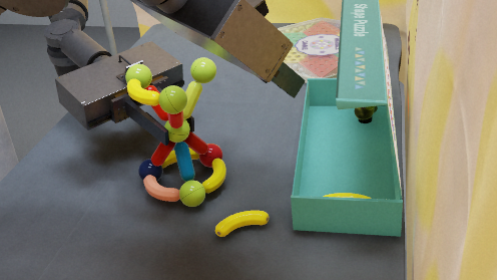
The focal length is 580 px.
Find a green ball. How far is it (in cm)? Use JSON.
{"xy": [190, 192], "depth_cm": 74.5}
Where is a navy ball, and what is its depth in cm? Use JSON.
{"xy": [155, 171], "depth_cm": 80.4}
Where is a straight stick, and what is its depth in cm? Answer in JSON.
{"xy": [186, 160], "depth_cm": 76.0}
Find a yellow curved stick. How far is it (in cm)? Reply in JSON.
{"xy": [222, 230], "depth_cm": 69.9}
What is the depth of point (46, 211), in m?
0.786
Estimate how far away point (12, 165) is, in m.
1.132
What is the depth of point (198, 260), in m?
0.678
